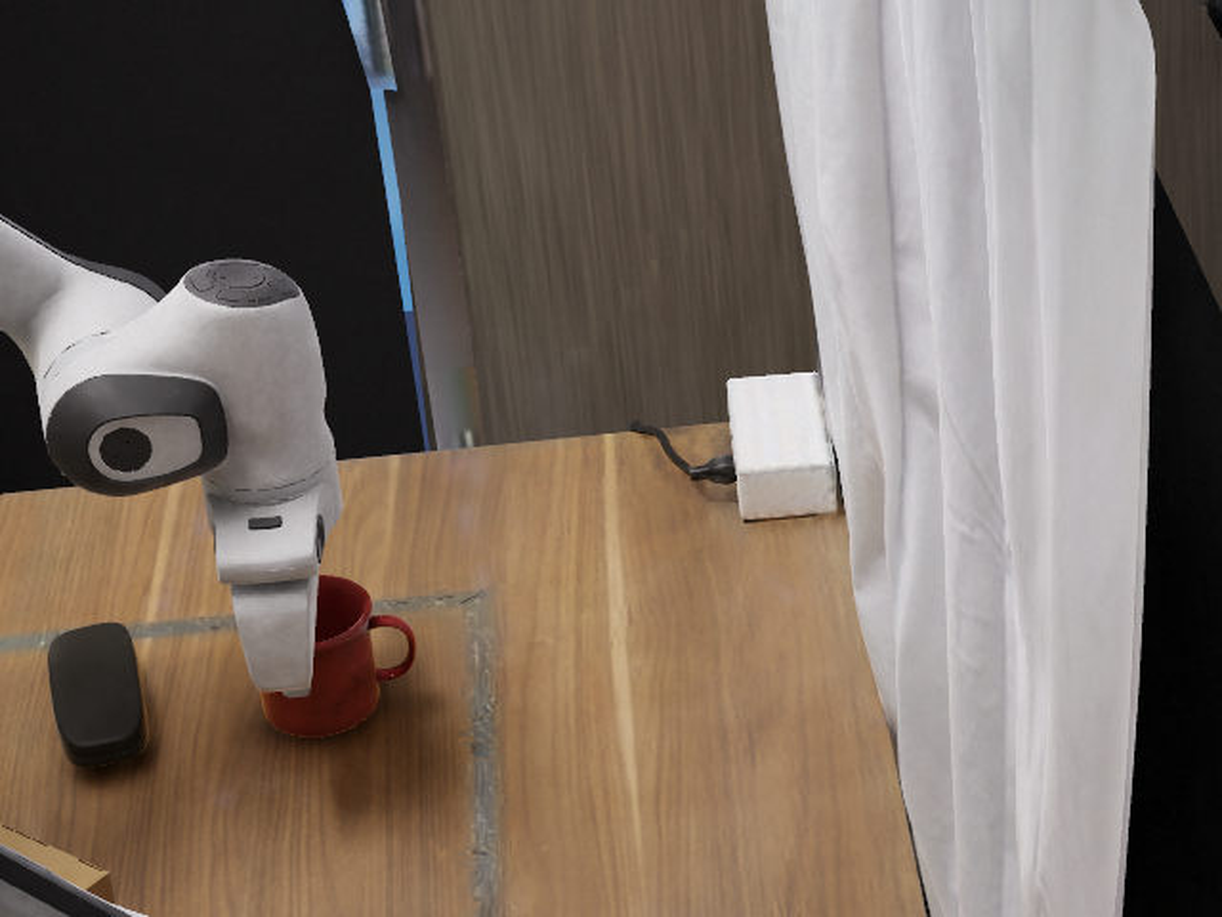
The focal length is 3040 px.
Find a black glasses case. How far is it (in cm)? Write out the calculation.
Location: (111, 721)
Edge pixels: (51, 702), (142, 687)
Size in pixels = √((142 - 51)² + (702 - 687)²) = 92 px
Actual size ≈ 6.3 cm
Distance from the camera = focal length × actual size / size in pixels = 3040 × 6.3 / 92 = 208.2 cm
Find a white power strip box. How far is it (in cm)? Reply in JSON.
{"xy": [778, 480], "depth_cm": 224.1}
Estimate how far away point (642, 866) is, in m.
1.93
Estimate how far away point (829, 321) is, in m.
2.15
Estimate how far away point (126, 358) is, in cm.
187.7
